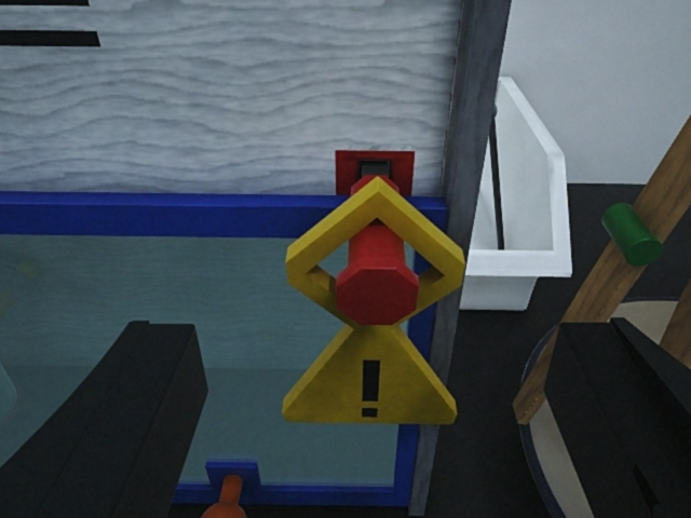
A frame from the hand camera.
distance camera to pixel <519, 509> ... 10.7 inches
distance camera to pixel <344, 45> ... 5.4 inches
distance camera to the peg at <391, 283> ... 4.6 inches
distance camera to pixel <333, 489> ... 10.2 inches
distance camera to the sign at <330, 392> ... 6.9 inches
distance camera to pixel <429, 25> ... 5.3 inches
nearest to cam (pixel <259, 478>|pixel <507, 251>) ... pixel <259, 478>
